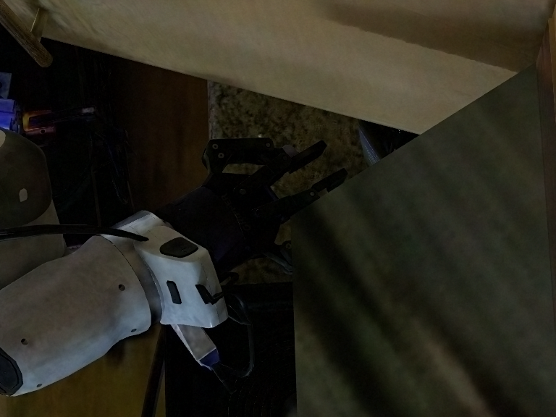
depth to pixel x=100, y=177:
2.58 m
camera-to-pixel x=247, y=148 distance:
1.23 m
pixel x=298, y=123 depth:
1.73 m
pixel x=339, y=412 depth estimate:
0.81 m
